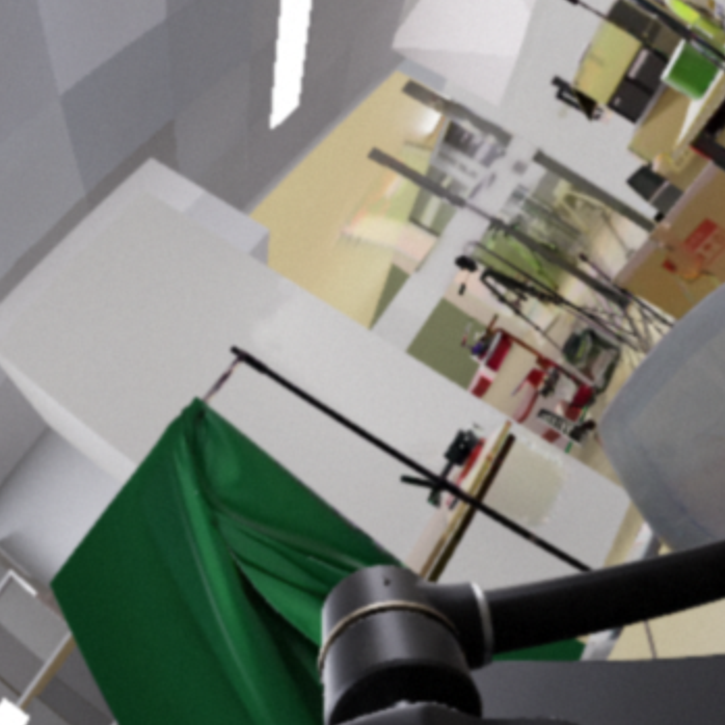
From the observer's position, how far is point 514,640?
0.172 metres

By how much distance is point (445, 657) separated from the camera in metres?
0.140

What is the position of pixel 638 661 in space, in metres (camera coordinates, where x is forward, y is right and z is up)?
(0.440, 0.211, -0.233)

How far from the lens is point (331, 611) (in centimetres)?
17.7

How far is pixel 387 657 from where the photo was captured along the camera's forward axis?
0.137 metres

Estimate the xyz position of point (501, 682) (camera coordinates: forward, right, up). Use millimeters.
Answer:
(673, 156, -363)

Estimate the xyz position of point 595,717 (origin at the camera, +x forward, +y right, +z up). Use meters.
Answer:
(0.442, 0.181, -0.281)

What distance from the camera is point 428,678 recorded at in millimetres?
135

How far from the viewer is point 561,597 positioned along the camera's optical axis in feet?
0.576

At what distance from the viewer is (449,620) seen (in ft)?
0.554

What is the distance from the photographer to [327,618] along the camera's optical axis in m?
0.177

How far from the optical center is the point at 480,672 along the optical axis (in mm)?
759
